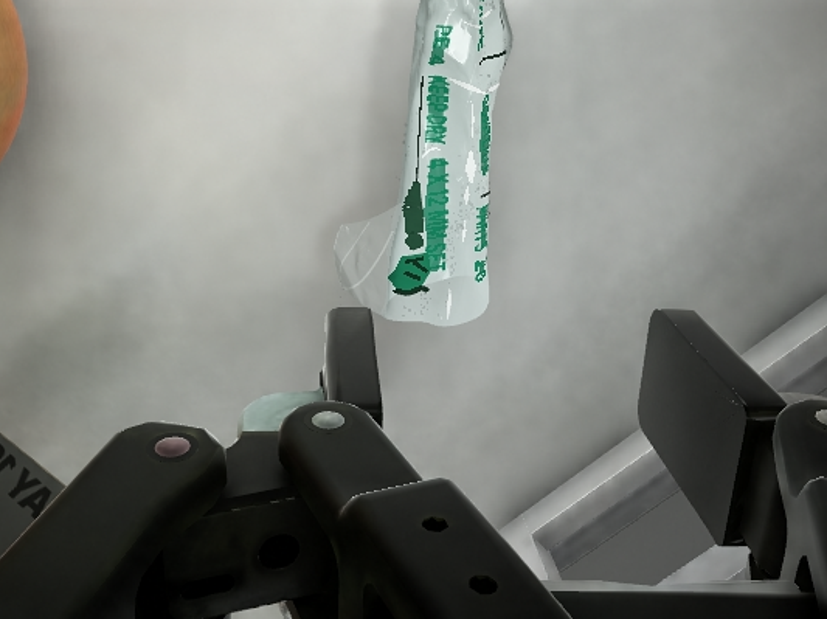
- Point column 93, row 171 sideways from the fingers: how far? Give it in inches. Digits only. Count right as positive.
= -3.4
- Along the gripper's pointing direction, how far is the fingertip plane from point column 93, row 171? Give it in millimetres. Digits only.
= 88
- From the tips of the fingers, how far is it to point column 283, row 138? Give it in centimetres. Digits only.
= 10.0
